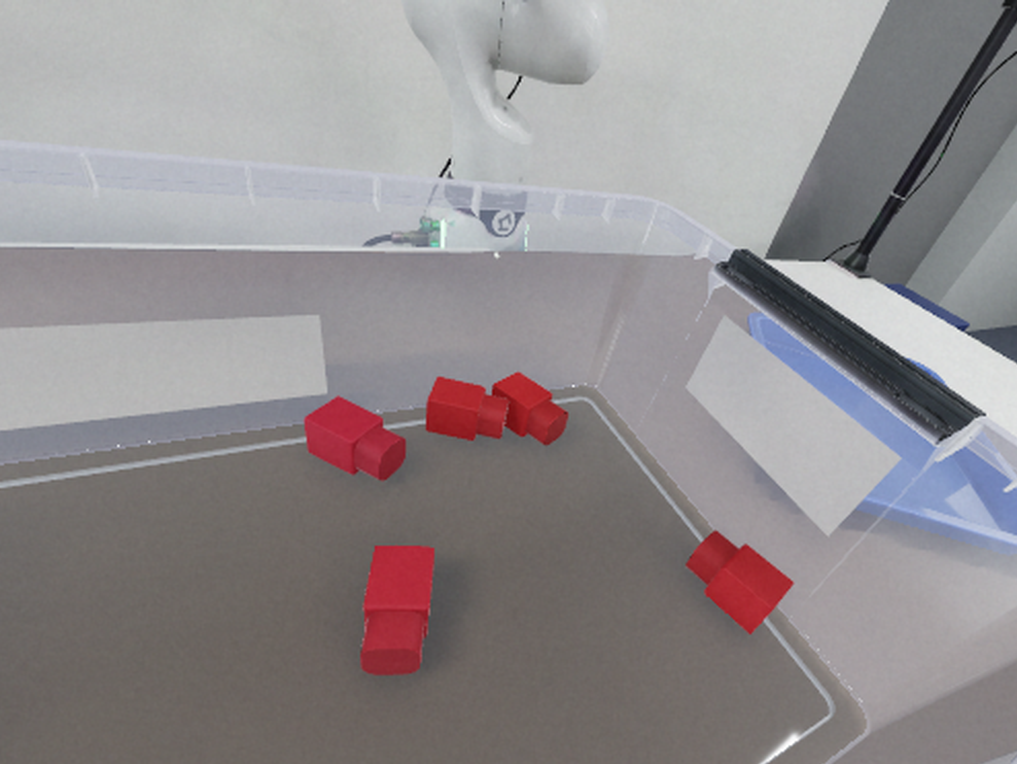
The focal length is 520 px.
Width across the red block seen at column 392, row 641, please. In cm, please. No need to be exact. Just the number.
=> 3
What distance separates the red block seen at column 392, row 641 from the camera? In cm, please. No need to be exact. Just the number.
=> 24
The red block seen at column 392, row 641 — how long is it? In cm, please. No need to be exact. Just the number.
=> 6
